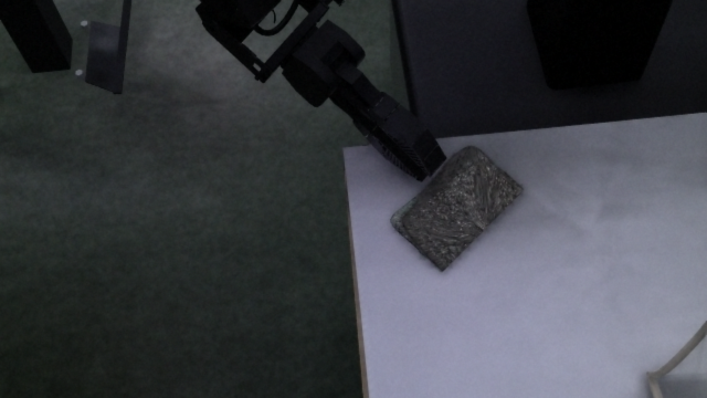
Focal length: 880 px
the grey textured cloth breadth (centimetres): 7.9
